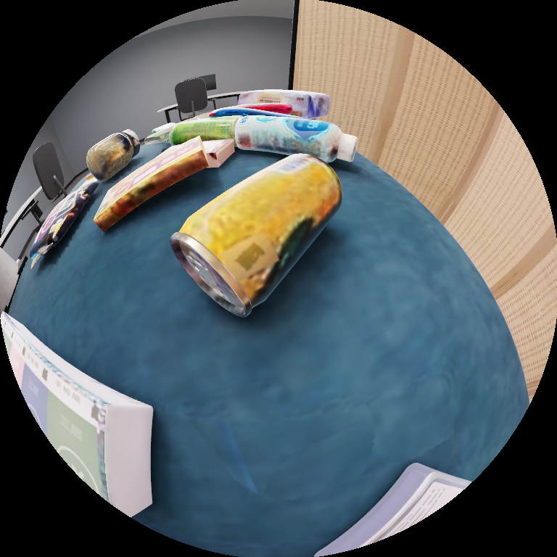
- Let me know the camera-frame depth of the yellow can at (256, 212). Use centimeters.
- 7.9 cm from the camera.
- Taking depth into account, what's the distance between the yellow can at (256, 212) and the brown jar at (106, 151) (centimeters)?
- The distance is about 40.0 cm.
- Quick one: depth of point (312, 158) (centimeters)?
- 11.0 cm, roughly.
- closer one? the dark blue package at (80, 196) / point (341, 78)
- the dark blue package at (80, 196)
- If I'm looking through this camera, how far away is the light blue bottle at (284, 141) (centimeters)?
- The depth is 21.4 cm.
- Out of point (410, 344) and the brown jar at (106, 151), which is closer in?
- I'd say point (410, 344).
